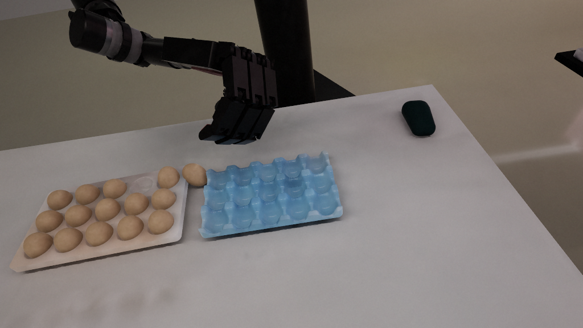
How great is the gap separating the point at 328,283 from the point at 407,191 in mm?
219

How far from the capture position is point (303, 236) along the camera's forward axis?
1.698 ft

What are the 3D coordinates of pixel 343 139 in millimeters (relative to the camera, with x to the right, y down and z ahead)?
(111, -52, 672)

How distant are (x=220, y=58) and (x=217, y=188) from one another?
0.260m

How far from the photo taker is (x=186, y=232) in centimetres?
55.4

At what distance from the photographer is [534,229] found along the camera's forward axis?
0.475 meters

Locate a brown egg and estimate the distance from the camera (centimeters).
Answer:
(190, 172), 60.0 centimeters

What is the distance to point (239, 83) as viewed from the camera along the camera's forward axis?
0.437m

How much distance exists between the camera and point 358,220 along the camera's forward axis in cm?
52.5

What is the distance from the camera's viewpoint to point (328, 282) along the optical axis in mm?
458

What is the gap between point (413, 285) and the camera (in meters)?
0.440

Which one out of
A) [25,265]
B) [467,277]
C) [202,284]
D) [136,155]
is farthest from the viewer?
[136,155]

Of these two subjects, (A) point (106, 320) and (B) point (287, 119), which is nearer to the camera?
(A) point (106, 320)

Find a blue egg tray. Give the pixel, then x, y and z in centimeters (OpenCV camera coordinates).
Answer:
(276, 199), at (-2.5, 6.1, 53.8)

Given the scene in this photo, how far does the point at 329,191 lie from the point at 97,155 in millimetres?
568

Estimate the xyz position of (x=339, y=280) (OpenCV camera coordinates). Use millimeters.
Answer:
(70, 171, 458)

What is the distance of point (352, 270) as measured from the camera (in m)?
0.467

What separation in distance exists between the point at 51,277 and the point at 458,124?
0.812 metres

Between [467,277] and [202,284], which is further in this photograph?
[202,284]

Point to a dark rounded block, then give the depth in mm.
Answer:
(417,123), 630 mm
